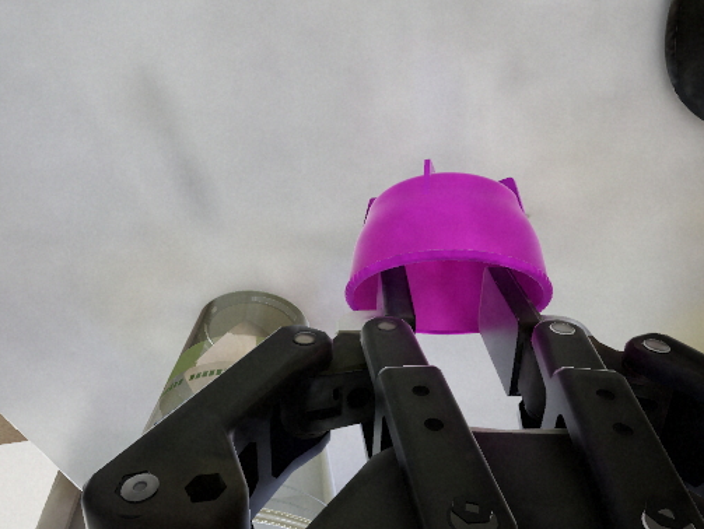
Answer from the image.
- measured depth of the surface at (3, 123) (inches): 7.8
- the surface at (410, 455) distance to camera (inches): 3.3
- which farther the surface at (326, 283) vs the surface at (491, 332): surface at (326, 283)
